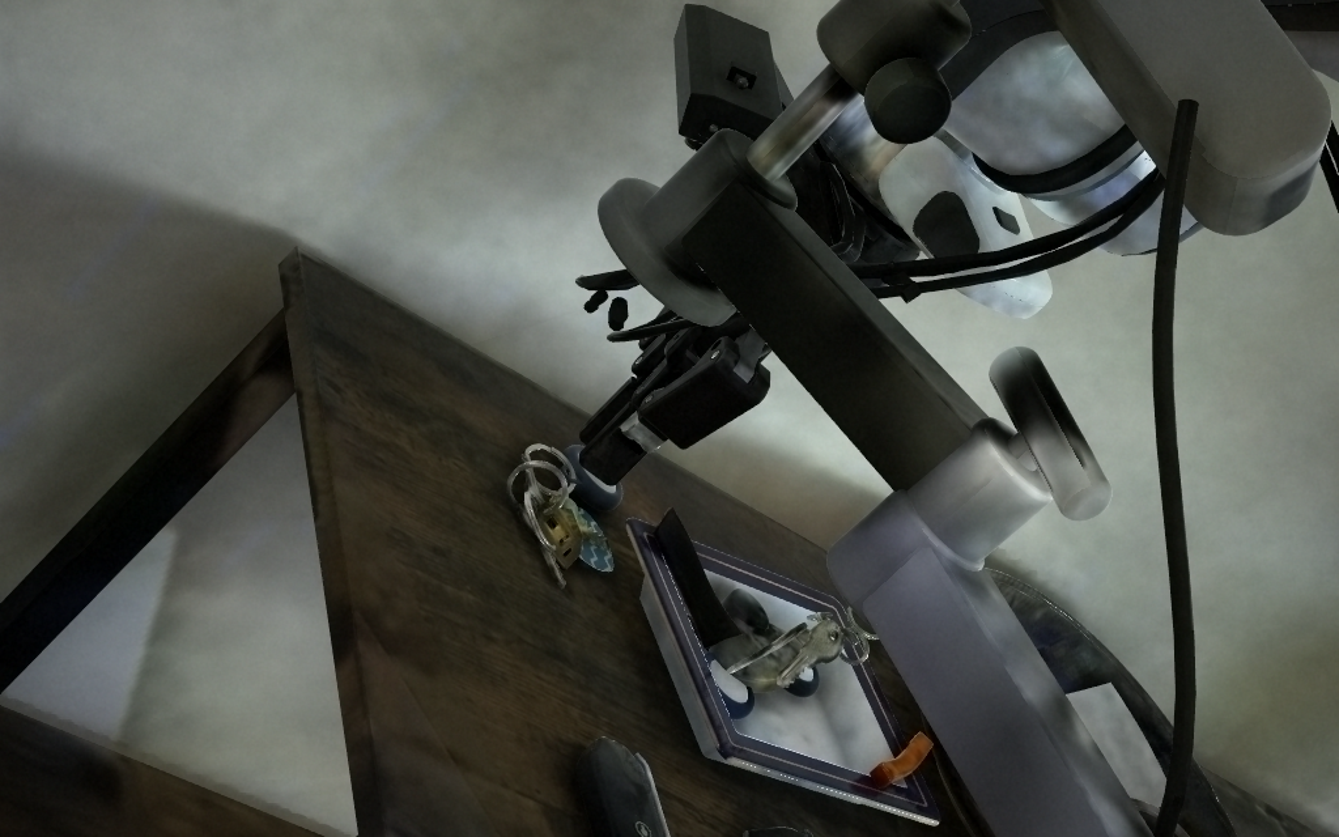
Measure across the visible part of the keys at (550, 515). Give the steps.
Real size: about 5.2 cm
Opposite edges: (517, 467), (578, 557)
Apparent size = sqrt((578 - 517)^2 + (557 - 467)^2) = 109 px
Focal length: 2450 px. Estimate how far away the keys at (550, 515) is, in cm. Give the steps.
Distance = focal length * real size / apparent size = 2450 * 5.2 / 109 = 116.9 cm
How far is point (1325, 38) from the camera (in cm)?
77.9
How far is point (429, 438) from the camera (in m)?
1.126
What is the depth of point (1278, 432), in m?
1.402
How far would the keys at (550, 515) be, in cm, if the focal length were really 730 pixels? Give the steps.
Distance = focal length * real size / apparent size = 730 * 5.2 / 109 = 34.8 cm
